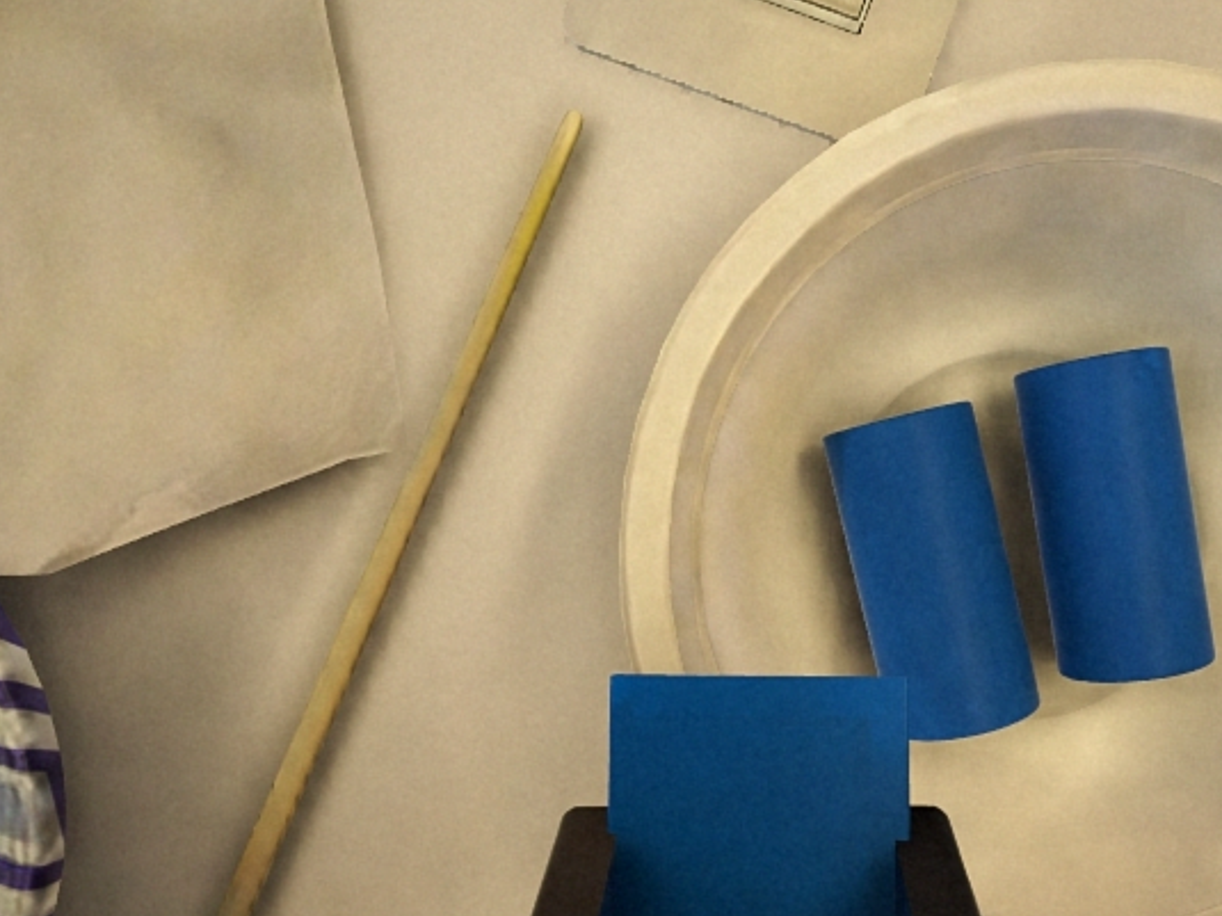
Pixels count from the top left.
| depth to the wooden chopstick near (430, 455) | 21.5 centimetres |
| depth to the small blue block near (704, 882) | 9.9 centimetres |
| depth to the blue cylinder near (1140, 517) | 18.6 centimetres |
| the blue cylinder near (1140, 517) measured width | 2.8 centimetres |
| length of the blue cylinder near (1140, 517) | 6.0 centimetres |
